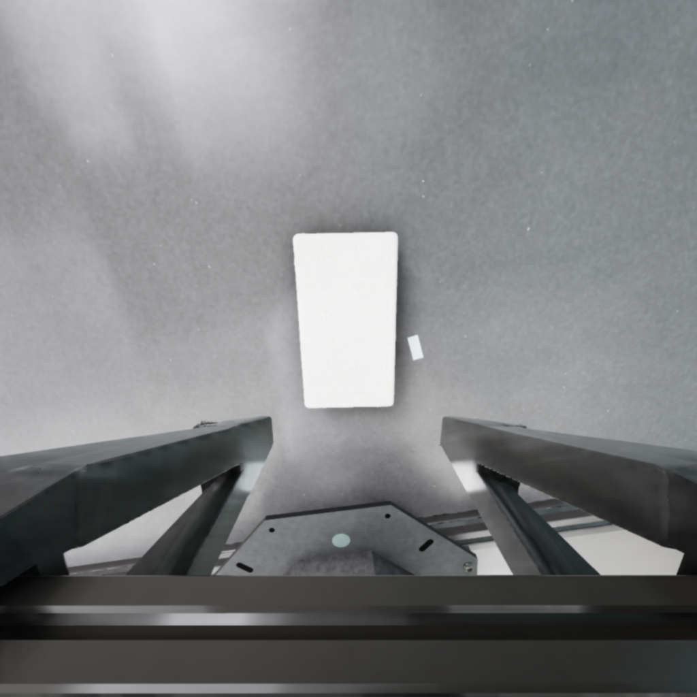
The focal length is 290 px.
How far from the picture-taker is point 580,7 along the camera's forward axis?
15.6cm

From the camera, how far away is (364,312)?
169 mm

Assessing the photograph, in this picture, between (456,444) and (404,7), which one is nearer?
(456,444)

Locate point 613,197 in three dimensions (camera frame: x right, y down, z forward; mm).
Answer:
(165, -94, 181)

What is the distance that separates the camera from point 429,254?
191 mm

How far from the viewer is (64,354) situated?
208 millimetres

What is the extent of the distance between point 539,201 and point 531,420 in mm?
156

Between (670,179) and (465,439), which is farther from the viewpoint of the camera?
(670,179)

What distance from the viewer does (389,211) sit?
18.2 centimetres

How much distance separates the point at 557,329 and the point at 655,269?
70mm

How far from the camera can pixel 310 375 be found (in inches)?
7.09

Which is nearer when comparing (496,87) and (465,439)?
(465,439)

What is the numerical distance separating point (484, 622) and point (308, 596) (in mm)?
19

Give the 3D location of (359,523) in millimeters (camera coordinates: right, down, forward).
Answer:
(8, 119, 198)

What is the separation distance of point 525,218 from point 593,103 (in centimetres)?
6.8

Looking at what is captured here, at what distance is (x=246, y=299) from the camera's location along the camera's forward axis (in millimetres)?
196

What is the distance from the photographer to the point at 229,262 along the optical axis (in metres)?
0.189

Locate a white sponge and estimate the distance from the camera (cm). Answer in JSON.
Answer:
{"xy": [346, 376], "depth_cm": 18.1}
